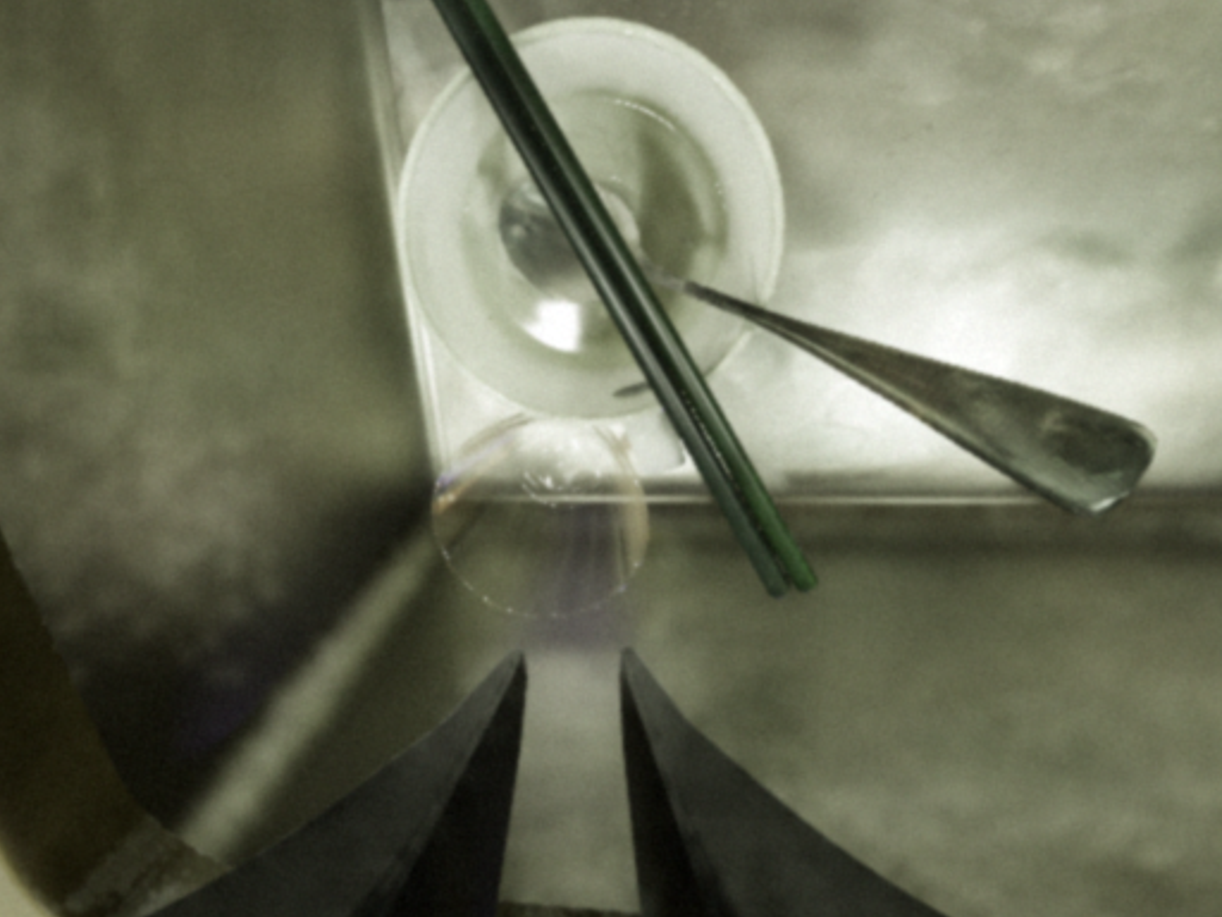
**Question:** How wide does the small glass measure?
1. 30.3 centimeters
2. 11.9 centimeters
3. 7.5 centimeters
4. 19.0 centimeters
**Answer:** 3. 7.5 centimeters

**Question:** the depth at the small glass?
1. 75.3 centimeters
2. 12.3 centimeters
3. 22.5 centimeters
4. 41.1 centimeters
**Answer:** 3. 22.5 centimeters

